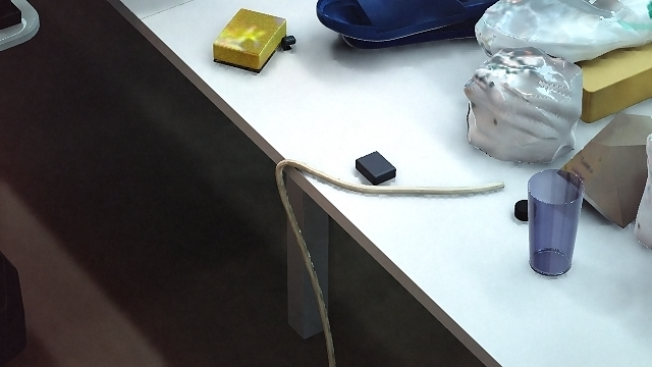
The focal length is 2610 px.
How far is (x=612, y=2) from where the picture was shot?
363.1cm

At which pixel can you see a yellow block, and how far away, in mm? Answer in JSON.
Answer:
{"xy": [249, 33], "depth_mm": 3714}

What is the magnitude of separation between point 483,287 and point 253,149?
148.0cm

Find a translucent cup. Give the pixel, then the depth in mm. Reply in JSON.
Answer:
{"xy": [546, 223], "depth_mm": 3293}

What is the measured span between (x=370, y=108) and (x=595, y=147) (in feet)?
1.196

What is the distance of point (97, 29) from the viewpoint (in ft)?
16.606

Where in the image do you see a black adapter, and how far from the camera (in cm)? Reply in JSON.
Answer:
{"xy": [365, 164], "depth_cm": 350.9}

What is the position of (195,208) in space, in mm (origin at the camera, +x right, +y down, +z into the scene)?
(-233, 44, 4636)

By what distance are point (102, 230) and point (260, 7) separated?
2.910 ft

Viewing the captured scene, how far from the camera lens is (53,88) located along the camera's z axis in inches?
193.40

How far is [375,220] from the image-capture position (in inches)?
135.60

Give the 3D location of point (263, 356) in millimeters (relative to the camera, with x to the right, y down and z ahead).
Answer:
(-104, 287, 4335)

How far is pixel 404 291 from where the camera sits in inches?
175.73

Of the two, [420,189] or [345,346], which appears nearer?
[420,189]

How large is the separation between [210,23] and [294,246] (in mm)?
590

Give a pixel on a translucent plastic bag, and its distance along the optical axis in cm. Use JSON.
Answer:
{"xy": [524, 117], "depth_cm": 349.6}

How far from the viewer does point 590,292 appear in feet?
10.938

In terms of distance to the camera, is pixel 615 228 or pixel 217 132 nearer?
pixel 615 228

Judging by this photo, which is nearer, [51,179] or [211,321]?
[211,321]

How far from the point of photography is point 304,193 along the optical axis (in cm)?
416.8

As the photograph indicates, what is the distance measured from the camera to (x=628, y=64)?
142.52 inches
